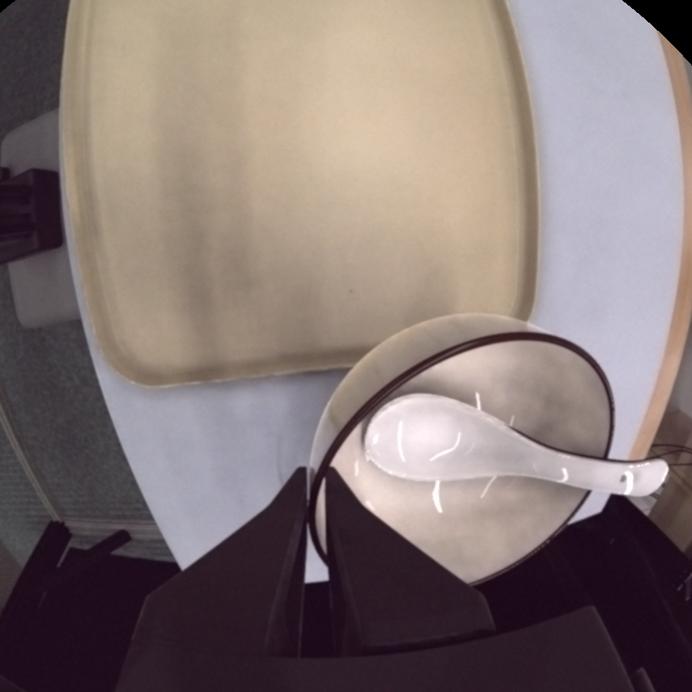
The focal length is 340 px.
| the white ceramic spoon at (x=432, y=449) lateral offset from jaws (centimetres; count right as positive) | 5.2 |
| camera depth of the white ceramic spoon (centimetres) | 14.6 |
